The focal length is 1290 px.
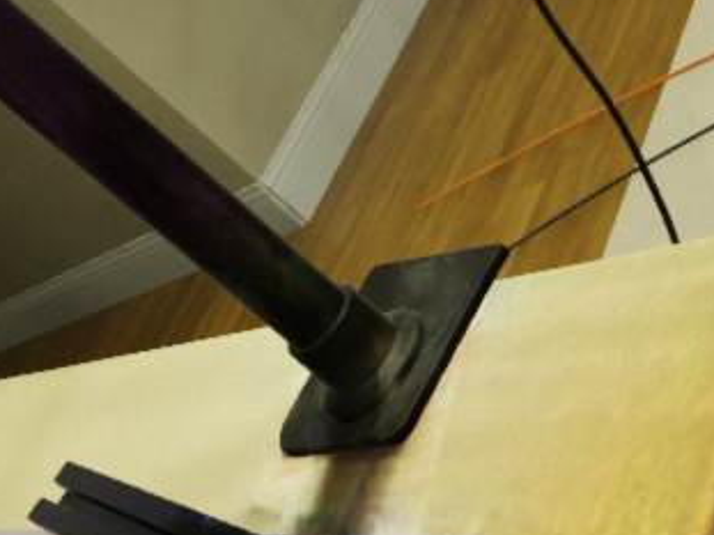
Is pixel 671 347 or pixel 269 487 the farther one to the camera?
pixel 269 487

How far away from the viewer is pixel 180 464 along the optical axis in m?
0.53

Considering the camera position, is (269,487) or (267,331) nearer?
(269,487)

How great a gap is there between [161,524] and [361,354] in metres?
0.08

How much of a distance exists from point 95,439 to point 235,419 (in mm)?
129

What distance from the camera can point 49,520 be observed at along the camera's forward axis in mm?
494

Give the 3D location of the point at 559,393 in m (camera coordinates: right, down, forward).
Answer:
(0.058, 0.036, 0.369)

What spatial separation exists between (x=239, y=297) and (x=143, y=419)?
0.626 feet

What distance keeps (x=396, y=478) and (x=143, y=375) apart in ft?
0.84

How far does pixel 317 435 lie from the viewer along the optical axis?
45.0 cm

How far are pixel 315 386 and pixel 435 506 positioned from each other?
0.352 ft

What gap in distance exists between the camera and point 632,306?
1.213 ft

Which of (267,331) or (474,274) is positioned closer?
(474,274)

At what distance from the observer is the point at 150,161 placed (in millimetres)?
398

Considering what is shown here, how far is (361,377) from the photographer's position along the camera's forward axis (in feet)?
1.43

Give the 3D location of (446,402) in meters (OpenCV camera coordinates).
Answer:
(0.028, 0.043, 0.411)

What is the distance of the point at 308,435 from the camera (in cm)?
45.5

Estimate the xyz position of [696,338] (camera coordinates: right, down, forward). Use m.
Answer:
(0.090, 0.019, 0.339)

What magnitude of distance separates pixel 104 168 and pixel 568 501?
171 millimetres

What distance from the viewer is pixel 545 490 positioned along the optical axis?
13.59 inches

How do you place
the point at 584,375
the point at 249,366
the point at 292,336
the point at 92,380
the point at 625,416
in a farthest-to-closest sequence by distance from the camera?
the point at 92,380, the point at 249,366, the point at 292,336, the point at 584,375, the point at 625,416

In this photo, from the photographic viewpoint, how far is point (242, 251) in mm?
414

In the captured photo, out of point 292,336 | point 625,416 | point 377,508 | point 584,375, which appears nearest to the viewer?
point 625,416
